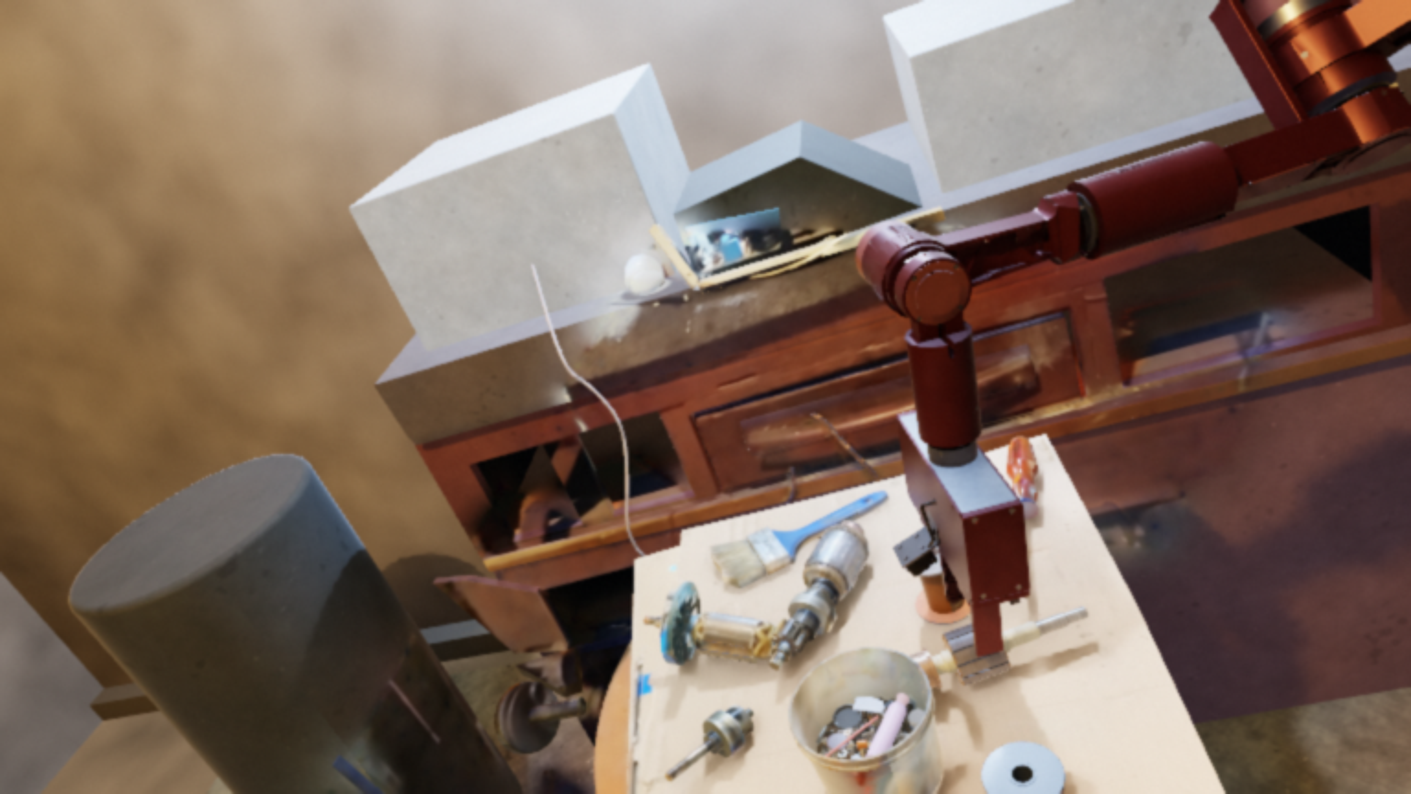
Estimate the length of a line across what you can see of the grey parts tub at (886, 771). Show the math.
Real size ≈ 11.2 cm
Opposite edges: (788, 720), (935, 720)
Size in the image = 935 - 788 = 147 px
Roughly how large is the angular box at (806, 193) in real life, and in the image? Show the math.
Real size ≈ 31.4 cm
Opposite edges: (668, 258), (887, 155)
Size in the image = √((887 - 668)² + (258 - 155)²) = 242 px
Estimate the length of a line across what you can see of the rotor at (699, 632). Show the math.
Real size ≈ 10.2 cm
Opposite edges: (663, 613), (756, 662)
Size in the image = √((756 - 663)² + (662 - 613)²) = 105 px
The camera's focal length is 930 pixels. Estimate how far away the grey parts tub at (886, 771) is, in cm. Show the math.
Depth = focal length · real size / size in the image = 930 · 11.2 / 147 = 70.9 cm
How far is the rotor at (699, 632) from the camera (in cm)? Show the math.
Depth = focal length · real size / size in the image = 930 · 10.2 / 105 = 90.3 cm
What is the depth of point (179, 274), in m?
1.863
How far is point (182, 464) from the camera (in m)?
2.119
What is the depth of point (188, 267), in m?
1.851
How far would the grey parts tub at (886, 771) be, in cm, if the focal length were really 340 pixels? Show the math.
Depth = focal length · real size / size in the image = 340 · 11.2 / 147 = 25.9 cm
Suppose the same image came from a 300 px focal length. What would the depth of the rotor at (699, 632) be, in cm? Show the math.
Depth = focal length · real size / size in the image = 300 · 10.2 / 105 = 29.1 cm
